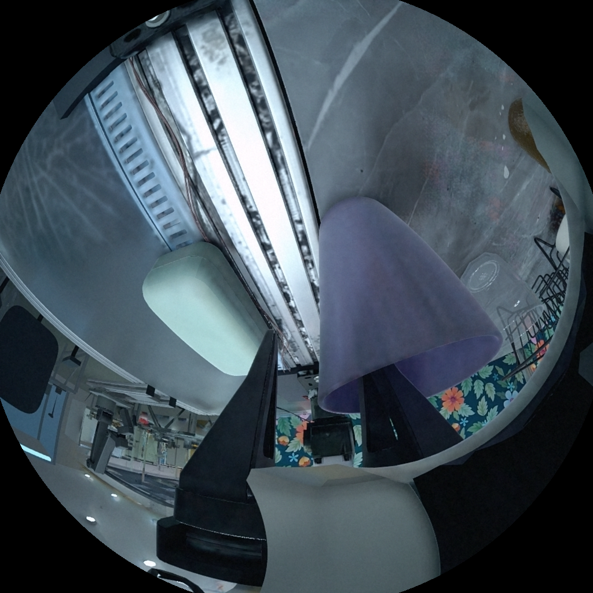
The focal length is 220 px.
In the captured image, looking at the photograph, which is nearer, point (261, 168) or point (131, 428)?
point (261, 168)

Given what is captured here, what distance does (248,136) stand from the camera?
0.108 m

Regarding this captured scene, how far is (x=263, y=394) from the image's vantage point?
0.219 ft

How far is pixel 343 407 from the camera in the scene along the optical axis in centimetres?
10.4

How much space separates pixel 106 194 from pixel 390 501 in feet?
0.718

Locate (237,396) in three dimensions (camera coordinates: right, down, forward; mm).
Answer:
(-20, 33, 65)

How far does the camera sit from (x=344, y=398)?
0.108m

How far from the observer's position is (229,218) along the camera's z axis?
152mm

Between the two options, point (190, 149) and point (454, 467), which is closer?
point (454, 467)

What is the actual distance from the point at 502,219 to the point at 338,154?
194 millimetres

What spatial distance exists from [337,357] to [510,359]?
95.9cm

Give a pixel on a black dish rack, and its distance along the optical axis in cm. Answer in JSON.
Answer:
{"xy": [529, 358], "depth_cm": 16.2}

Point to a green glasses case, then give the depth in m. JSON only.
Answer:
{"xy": [200, 289], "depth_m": 0.139}

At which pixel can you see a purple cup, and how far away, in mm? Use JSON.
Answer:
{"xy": [367, 270], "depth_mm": 82}

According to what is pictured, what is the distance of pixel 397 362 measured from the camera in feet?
0.412

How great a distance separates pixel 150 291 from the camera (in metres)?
0.138

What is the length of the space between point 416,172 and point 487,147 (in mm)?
80

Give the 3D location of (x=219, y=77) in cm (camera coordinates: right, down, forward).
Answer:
(-4.6, -13.0, 7.5)

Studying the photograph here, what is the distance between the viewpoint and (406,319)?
0.193 ft

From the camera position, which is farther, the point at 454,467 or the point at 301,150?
the point at 301,150
